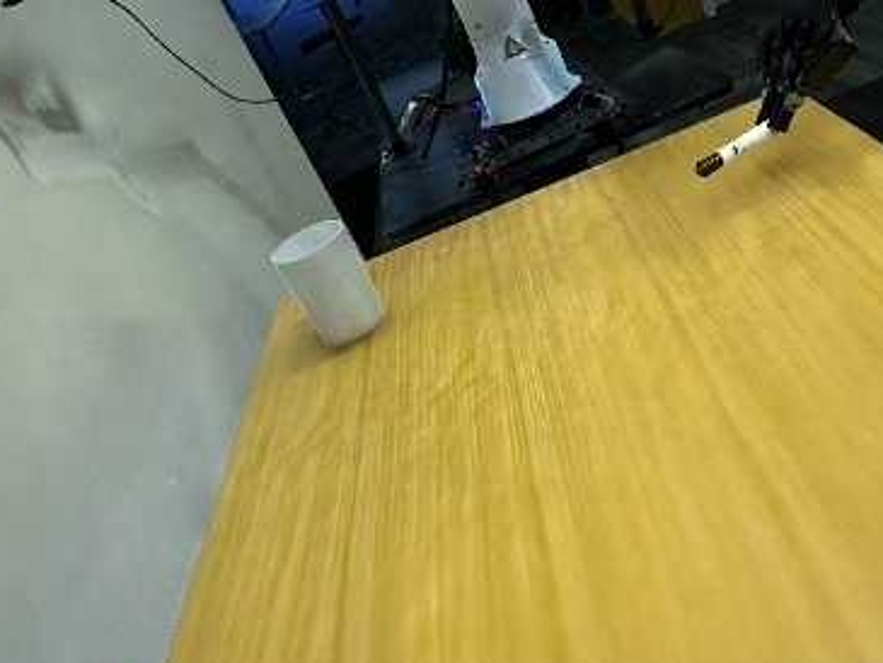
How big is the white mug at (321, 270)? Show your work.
Real span ~ 14.7 cm
Edges: (301, 230), (356, 340)
Apparent span = sqrt((356 - 301)**2 + (340 - 230)**2) = 123 px
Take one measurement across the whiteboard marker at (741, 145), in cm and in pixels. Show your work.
Real span ~ 5.9 cm
Edges: (722, 157), (769, 128)
Apparent span = sqrt((769 - 722)**2 + (157 - 128)**2) = 55 px
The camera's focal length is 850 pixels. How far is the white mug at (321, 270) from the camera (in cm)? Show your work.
Depth = focal length * real span / apparent span = 850 * 14.7 / 123 = 101.6 cm
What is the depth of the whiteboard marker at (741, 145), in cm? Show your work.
Depth = focal length * real span / apparent span = 850 * 5.9 / 55 = 91.2 cm
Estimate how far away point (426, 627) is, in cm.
59.3
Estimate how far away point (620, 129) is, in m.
1.324
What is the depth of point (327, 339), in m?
1.001
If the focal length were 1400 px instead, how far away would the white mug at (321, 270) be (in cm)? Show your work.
Depth = focal length * real span / apparent span = 1400 * 14.7 / 123 = 167.3 cm
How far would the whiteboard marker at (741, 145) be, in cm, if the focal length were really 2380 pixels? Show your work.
Depth = focal length * real span / apparent span = 2380 * 5.9 / 55 = 255.3 cm
